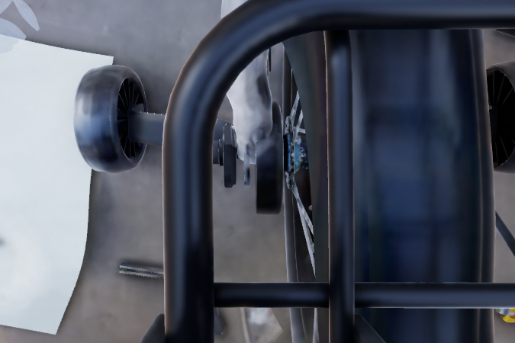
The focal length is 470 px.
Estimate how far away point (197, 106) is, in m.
0.084
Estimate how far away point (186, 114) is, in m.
0.084
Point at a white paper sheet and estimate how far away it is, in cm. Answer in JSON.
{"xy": [32, 120], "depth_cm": 50.6}
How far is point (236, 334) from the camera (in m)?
0.518
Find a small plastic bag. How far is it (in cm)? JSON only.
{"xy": [268, 326], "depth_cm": 50.9}
